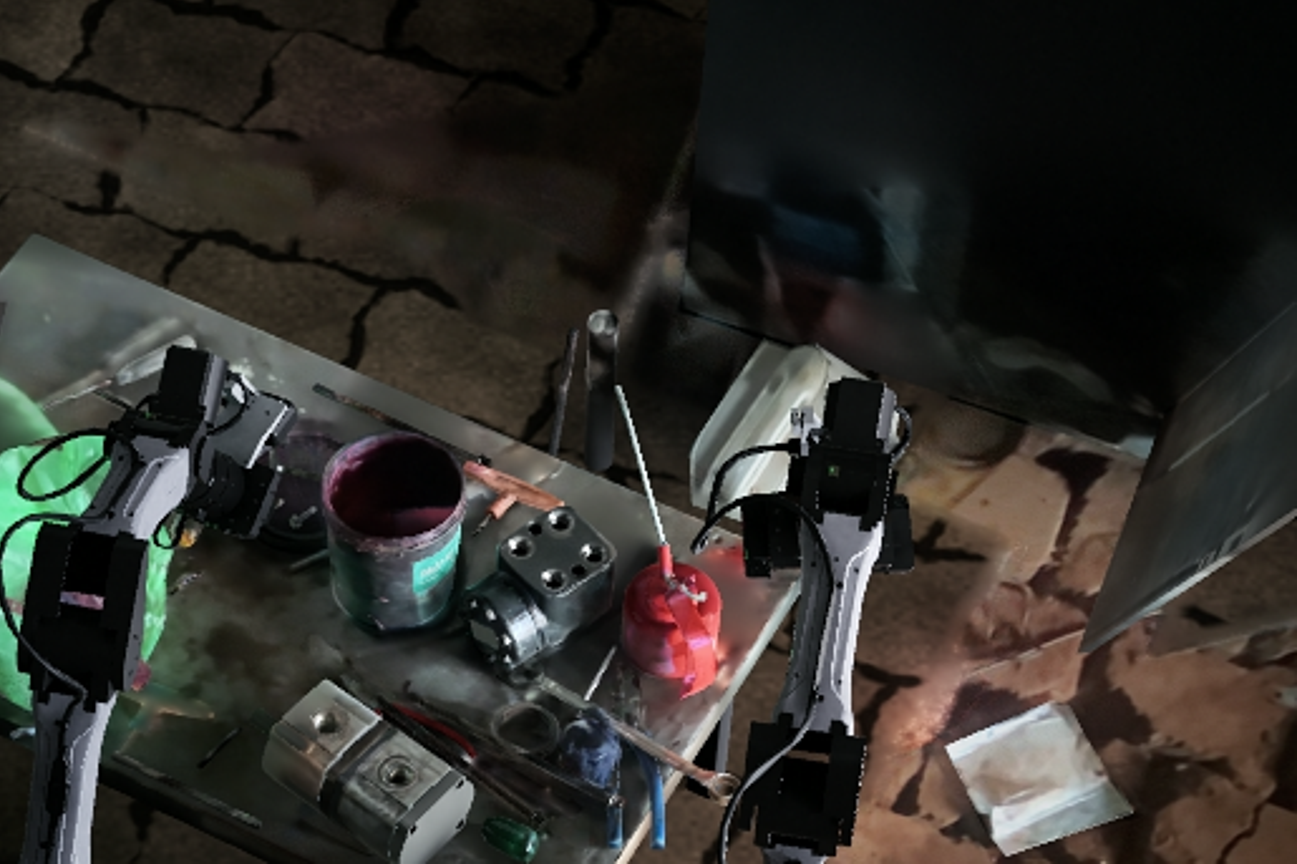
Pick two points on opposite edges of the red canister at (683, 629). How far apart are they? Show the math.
True size ≈ 8.6 cm
Edges: (622, 629), (717, 629)
Size in pixels = 717 − 622 = 95 px
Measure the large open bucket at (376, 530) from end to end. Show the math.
True size ≈ 18.3 cm
Edges: (394, 430), (394, 629)
Size in pixels = 629 − 430 = 199 px
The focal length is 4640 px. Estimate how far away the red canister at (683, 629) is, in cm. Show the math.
Distance from the camera = focal length × true size ÷ size in pixels = 4640 × 8.6 ÷ 95 = 420.0 cm
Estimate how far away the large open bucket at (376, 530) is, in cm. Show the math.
Distance from the camera = focal length × true size ÷ size in pixels = 4640 × 18.3 ÷ 199 = 426.7 cm
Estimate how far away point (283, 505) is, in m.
4.331
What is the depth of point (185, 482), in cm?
393.6
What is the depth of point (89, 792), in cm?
381.3
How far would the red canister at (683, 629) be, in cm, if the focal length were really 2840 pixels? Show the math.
Distance from the camera = focal length × true size ÷ size in pixels = 2840 × 8.6 ÷ 95 = 257.1 cm
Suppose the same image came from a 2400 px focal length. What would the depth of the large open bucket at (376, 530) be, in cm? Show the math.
Distance from the camera = focal length × true size ÷ size in pixels = 2400 × 18.3 ÷ 199 = 220.7 cm
